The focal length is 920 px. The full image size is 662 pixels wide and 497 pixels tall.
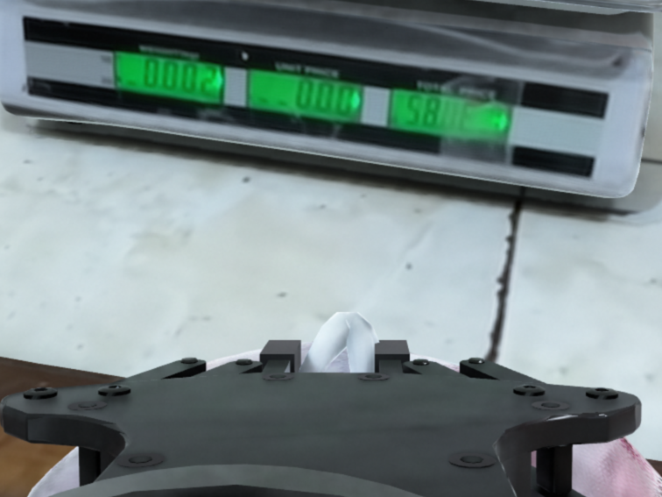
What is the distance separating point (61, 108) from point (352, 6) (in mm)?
157

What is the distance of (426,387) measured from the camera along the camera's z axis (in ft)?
0.446

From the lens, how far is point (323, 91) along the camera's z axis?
0.422 meters

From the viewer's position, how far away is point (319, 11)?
1.353ft

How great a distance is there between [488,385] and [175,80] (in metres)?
0.332

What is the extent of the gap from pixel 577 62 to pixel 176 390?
30.3 centimetres

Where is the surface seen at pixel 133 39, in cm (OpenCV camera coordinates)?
(-9.3, -9.8, 43.6)

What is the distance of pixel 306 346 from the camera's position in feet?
0.729

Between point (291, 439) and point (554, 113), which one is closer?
point (291, 439)

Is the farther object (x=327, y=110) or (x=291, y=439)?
(x=327, y=110)

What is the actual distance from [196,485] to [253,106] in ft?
1.309

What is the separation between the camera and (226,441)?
0.108 metres

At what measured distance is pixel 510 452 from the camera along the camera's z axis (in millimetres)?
112

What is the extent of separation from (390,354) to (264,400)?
0.183 feet

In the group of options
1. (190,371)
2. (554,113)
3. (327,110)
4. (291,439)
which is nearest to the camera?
(291,439)

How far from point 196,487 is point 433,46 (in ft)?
1.233

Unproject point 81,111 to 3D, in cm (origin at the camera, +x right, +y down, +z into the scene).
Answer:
(-12.4, -6.8, 46.2)

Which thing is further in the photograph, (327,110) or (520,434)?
(327,110)

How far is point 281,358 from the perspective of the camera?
181 millimetres

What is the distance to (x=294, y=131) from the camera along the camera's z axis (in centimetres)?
43.3

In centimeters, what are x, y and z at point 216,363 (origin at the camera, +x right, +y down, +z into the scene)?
(-2.8, 2.9, 23.0)

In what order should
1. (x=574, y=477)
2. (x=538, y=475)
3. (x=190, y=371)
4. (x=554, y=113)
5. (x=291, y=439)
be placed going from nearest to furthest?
(x=291, y=439) → (x=538, y=475) → (x=190, y=371) → (x=574, y=477) → (x=554, y=113)

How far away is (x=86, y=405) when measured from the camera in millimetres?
126
